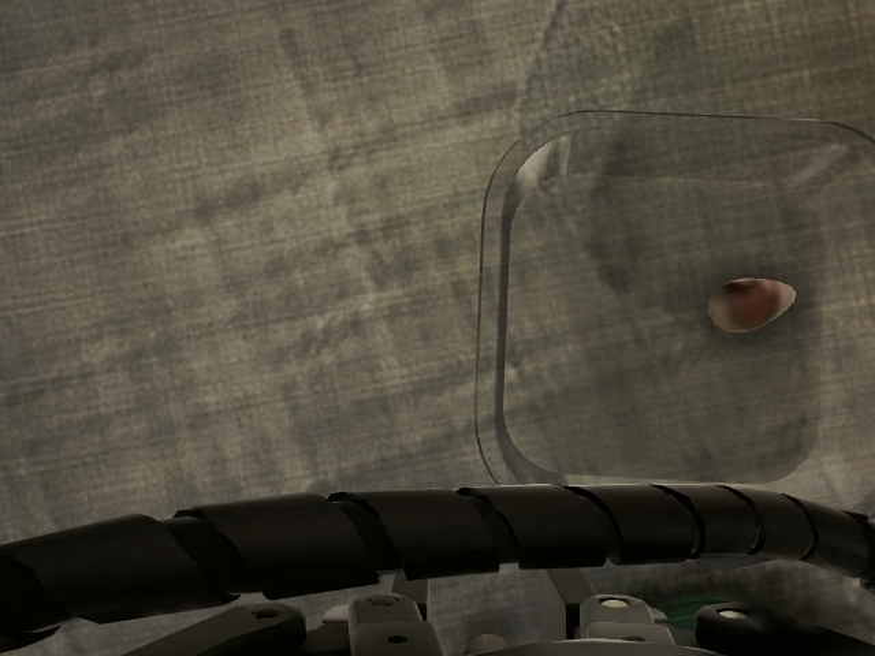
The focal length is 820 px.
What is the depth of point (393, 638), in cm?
11.1
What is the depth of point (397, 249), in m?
0.200
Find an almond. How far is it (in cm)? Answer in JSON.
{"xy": [741, 301], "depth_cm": 18.9}
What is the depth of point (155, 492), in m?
0.199
